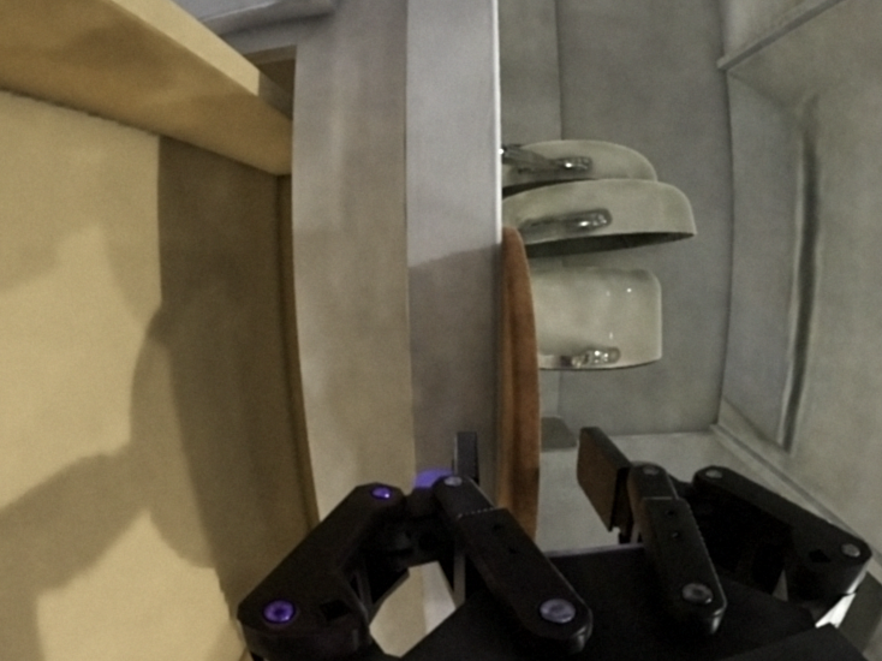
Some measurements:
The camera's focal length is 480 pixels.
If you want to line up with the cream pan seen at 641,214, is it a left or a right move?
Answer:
right
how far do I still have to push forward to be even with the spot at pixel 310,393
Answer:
6.9 cm
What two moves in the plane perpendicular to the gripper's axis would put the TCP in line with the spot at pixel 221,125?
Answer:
15.2 cm left, 14.8 cm up
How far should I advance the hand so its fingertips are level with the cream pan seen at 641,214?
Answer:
34.5 cm
